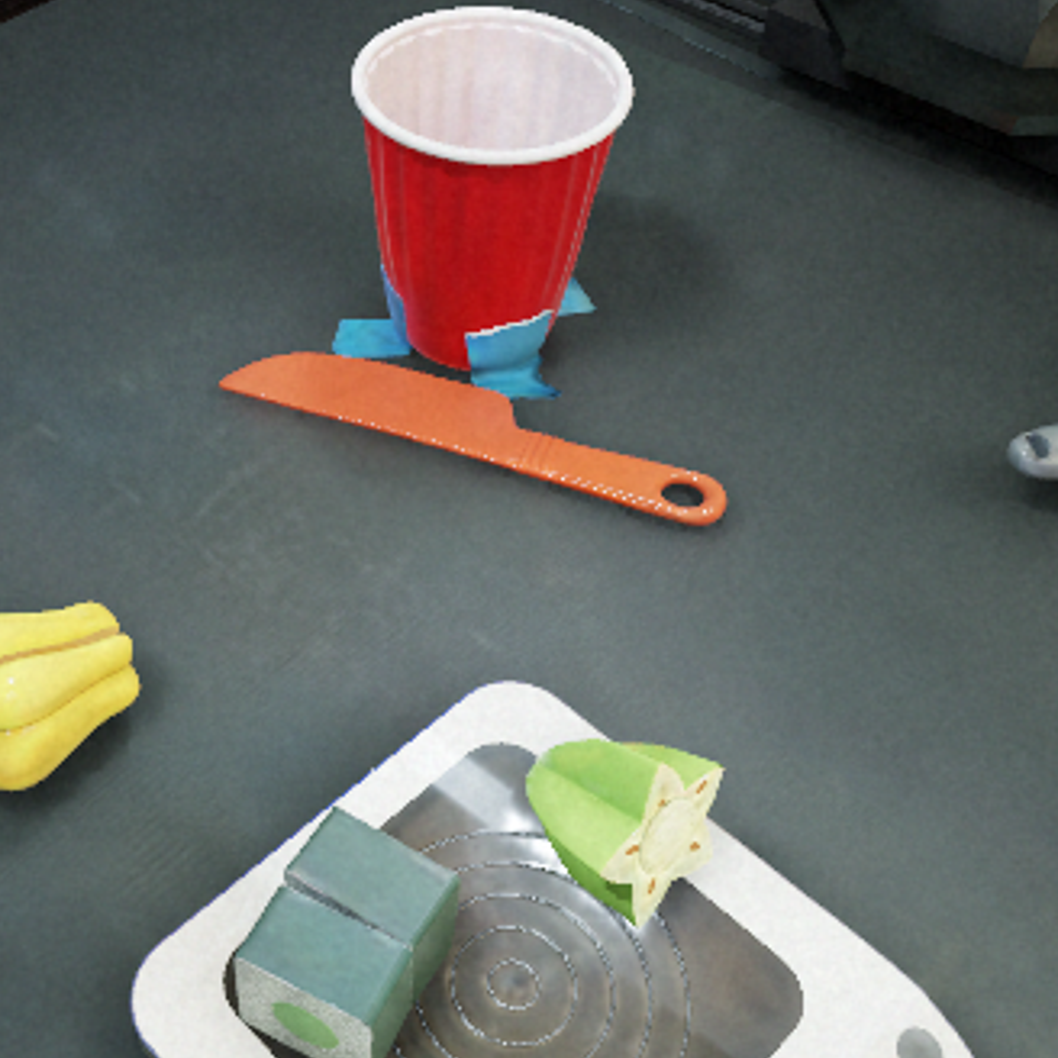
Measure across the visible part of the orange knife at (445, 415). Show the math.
Physical size ≈ 19.0 cm
Endpoints: (259, 361), (725, 497)
Size in pixels = √((725 - 259)² + (497 - 361)²) = 485 px
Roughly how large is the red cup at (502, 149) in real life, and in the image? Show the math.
Physical size ≈ 12.0 cm
Endpoints: (478, 6), (531, 318)
Size in pixels = √((531 - 478)² + (318 - 6)²) = 316 px
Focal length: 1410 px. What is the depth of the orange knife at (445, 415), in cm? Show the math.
Distance = focal length · physical size / size in pixels = 1410 · 19.0 / 485 = 55.2 cm
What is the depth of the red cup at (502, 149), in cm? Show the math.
Distance = focal length · physical size / size in pixels = 1410 · 12.0 / 316 = 53.5 cm
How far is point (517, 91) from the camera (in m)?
0.55
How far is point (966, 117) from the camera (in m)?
0.65
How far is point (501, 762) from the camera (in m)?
0.40
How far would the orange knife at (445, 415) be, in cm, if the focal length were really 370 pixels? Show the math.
Distance = focal length · physical size / size in pixels = 370 · 19.0 / 485 = 14.5 cm
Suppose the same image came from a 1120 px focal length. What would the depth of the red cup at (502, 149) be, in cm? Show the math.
Distance = focal length · physical size / size in pixels = 1120 · 12.0 / 316 = 42.5 cm
